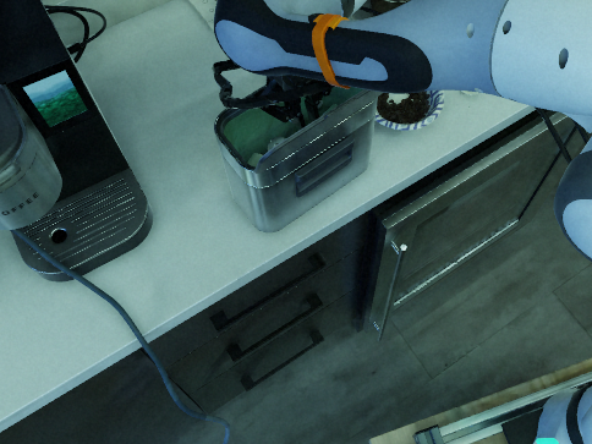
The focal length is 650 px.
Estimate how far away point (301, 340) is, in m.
1.603
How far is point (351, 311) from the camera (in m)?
1.679
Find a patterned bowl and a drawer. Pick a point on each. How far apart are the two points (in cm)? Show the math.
Patterned bowl: at (439, 100), depth ≈ 117.6 cm
Drawer: at (324, 285), depth ≈ 136.6 cm
Gap across the image ≈ 43.5 cm
Depth gap = 136.6 - 117.6 = 19.0 cm
Total distance = sqrt(gap across the image^2 + depth gap^2) = sqrt(43.5^2 + 19.0^2) = 47.5 cm
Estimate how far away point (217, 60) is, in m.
1.246
